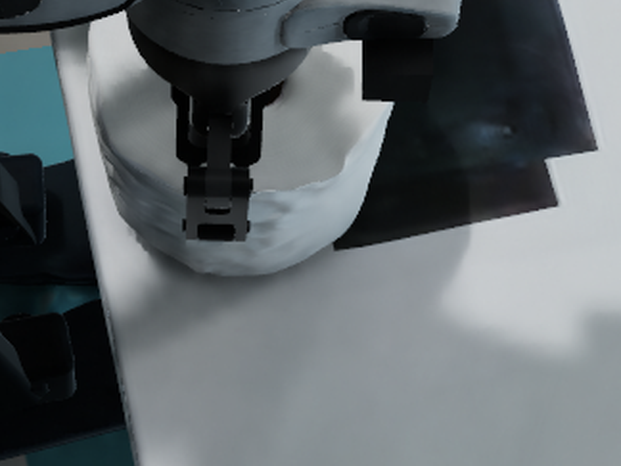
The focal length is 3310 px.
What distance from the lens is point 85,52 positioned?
1526 millimetres

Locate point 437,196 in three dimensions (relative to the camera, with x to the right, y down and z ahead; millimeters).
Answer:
(58, -17, 1506)

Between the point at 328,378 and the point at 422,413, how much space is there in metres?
0.044

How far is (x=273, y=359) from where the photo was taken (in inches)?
58.06

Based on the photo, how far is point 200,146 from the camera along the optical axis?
1.312 metres

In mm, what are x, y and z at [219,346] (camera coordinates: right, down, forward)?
(-41, 50, 1476)

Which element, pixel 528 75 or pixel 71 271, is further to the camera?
pixel 71 271

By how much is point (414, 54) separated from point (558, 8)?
12.99 inches

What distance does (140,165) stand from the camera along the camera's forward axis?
1.396 meters

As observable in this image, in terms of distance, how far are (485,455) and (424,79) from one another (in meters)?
0.286

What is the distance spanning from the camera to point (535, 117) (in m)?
1.522

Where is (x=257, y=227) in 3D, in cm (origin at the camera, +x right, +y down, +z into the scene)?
(-2.3, -0.2, 143.1)

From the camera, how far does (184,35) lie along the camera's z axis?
119.9 centimetres

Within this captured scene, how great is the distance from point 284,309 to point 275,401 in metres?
0.044

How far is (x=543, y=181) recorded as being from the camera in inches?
59.46

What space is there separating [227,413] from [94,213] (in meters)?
0.112

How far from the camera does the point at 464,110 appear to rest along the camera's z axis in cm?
152.2

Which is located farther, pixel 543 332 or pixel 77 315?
pixel 77 315

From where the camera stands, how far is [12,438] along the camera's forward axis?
2.163m

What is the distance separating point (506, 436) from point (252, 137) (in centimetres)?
23.0
